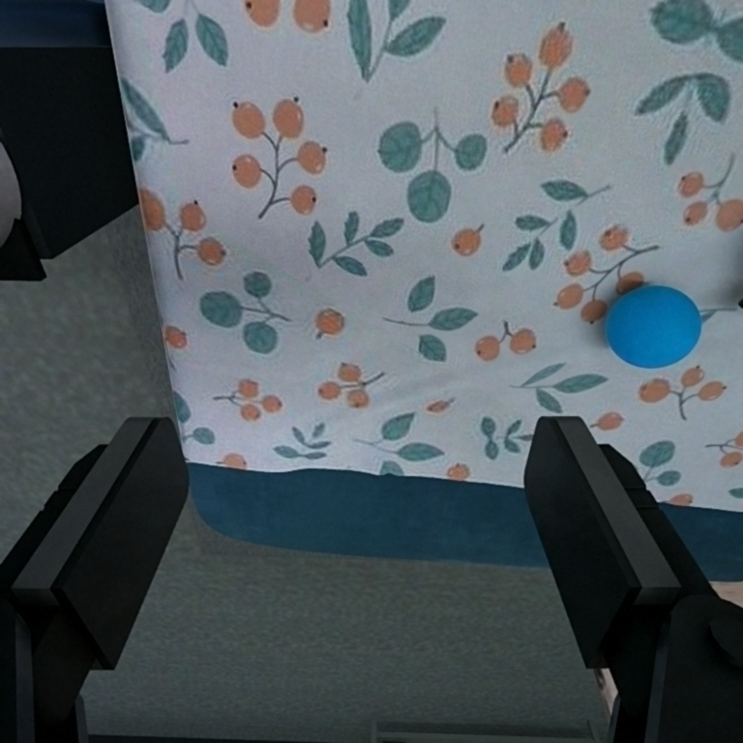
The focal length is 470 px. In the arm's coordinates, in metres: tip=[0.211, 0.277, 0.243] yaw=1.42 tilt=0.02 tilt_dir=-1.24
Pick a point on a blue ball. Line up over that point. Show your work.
Blue ball: pixel (659, 312)
Spot straight below the gripper: (374, 165)
Gap right in the picture: about 0.202 m
Gap up in the picture: about -0.087 m
Picture right, in the arm's axes = (cos(yaw), sin(yaw)) = (cos(1.42), sin(1.42)) = (0.150, 0.989)
Picture up, in the arm's axes = (-sin(yaw), cos(yaw)) = (-0.989, 0.150)
Move = gap right * picture right + gap up * picture up = 0.202 * (0.150, 0.989) + (-0.087) * (-0.989, 0.150) = (0.116, 0.187) m
New position = tip + move = (0.211, 0.277) + (0.116, 0.187) = (0.327, 0.464) m
Distance to move = sqrt(0.116^2 + 0.187^2) = 0.220 m
Lined up to begin with (within 0.02 m)? 0.220 >= 0.02, so no
